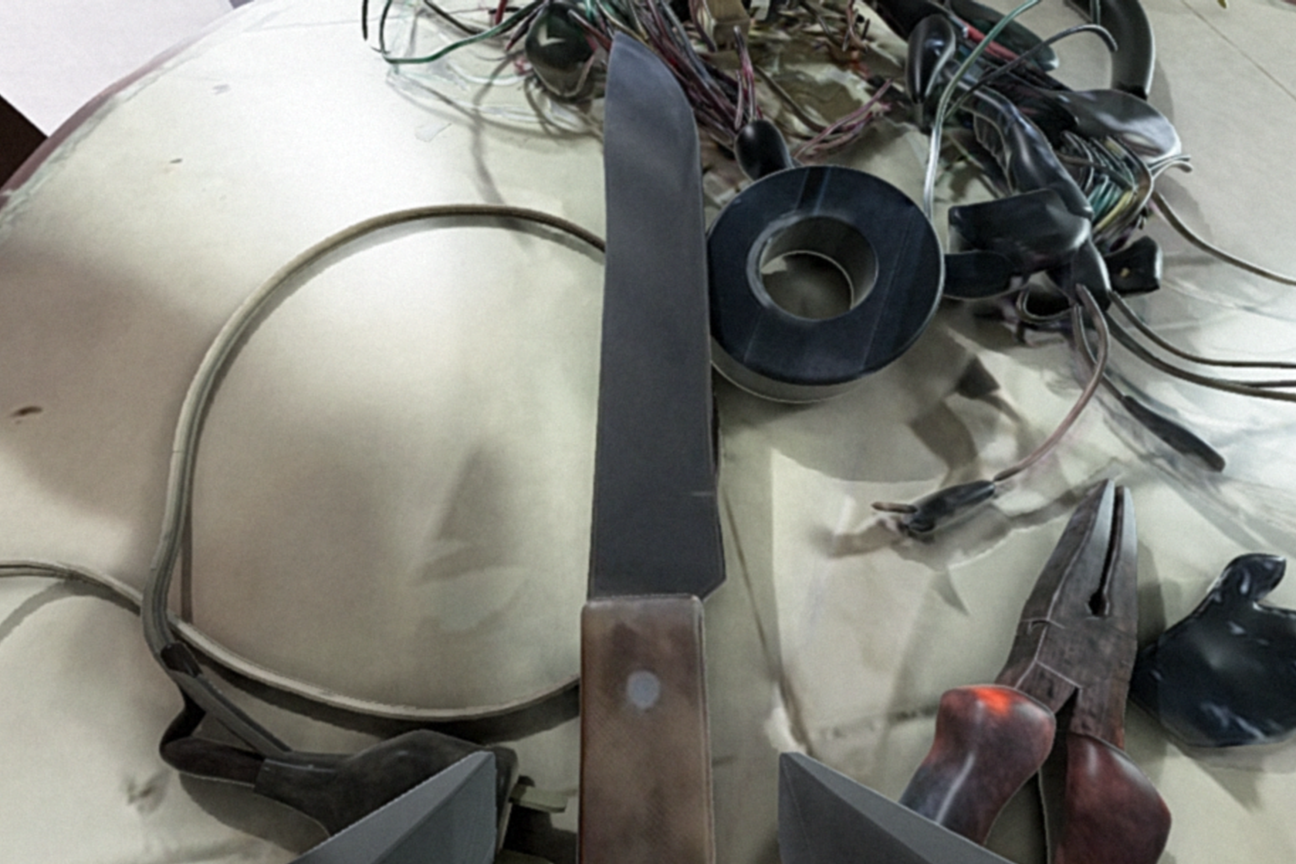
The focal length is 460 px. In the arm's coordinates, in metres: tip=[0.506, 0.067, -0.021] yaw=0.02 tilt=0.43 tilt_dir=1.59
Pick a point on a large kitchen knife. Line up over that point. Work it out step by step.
Large kitchen knife: at (660, 705)
Going straight down, the gripper lands at: (632, 754)
Gap right in the picture ≈ 0.006 m
Gap up in the picture ≈ 0.009 m
Picture right, in the arm's axes = (cos(yaw), sin(yaw)) = (cos(0.02), sin(0.02)) = (1.000, 0.020)
Picture up, in the arm's axes = (-sin(yaw), cos(yaw)) = (-0.020, 1.000)
Move = gap right × picture right + gap up × picture up = 0.006 × (1.000, 0.020) + 0.009 × (-0.020, 1.000) = (0.006, 0.009) m
New position = tip + move = (0.506, 0.067) + (0.006, 0.009) = (0.512, 0.076) m
Length of the move = √(0.006² + 0.009²) = 0.011 m
Lined up already (within 0.02 m)? 0.011 < 0.02, so yes
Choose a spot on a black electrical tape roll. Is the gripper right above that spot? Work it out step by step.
Black electrical tape roll: at (863, 212)
Going straight down, the gripper lands at: (632, 754)
Gap right in the picture ≈ 0.072 m
Gap up in the picture ≈ 0.141 m
Picture right, in the arm's axes = (cos(yaw), sin(yaw)) = (cos(0.02), sin(0.02)) = (1.000, 0.020)
Picture up, in the arm's axes = (-sin(yaw), cos(yaw)) = (-0.020, 1.000)
Move = gap right × picture right + gap up × picture up = 0.072 × (1.000, 0.020) + 0.141 × (-0.020, 1.000) = (0.069, 0.142) m
New position = tip + move = (0.506, 0.067) + (0.069, 0.142) = (0.575, 0.209) m
Length of the move = √(0.069² + 0.142²) = 0.158 m
Lined up (within 0.02 m)? 0.158 ≥ 0.02, so no
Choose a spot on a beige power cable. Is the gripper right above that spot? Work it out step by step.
Beige power cable: at (172, 527)
Going straight down, the gripper lands at: (632, 754)
Gap right in the picture ≈ -0.124 m
Gap up in the picture ≈ 0.050 m
Picture right, in the arm's axes = (cos(yaw), sin(yaw)) = (cos(0.02), sin(0.02)) = (1.000, 0.020)
Picture up, in the arm's axes = (-sin(yaw), cos(yaw)) = (-0.020, 1.000)
Move = gap right × picture right + gap up × picture up = -0.124 × (1.000, 0.020) + 0.050 × (-0.020, 1.000) = (-0.125, 0.048) m
New position = tip + move = (0.506, 0.067) + (-0.125, 0.048) = (0.381, 0.115) m
Length of the move = √((-0.125)² + 0.048²) = 0.134 m
Lined up (within 0.02 m)? 0.134 ≥ 0.02, so no
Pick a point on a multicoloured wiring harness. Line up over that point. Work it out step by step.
Multicoloured wiring harness: at (988, 239)
Going straight down, the gripper lands at: (632, 754)
Gap right in the picture ≈ 0.115 m
Gap up in the picture ≈ 0.139 m
Picture right, in the arm's axes = (cos(yaw), sin(yaw)) = (cos(0.02), sin(0.02)) = (1.000, 0.020)
Picture up, in the arm's axes = (-sin(yaw), cos(yaw)) = (-0.020, 1.000)
Move = gap right × picture right + gap up × picture up = 0.115 × (1.000, 0.020) + 0.139 × (-0.020, 1.000) = (0.112, 0.141) m
New position = tip + move = (0.506, 0.067) + (0.112, 0.141) = (0.618, 0.208) m
Length of the move = √(0.112² + 0.141²) = 0.180 m
Lined up already (within 0.02 m)? 0.180 ≥ 0.02, so no
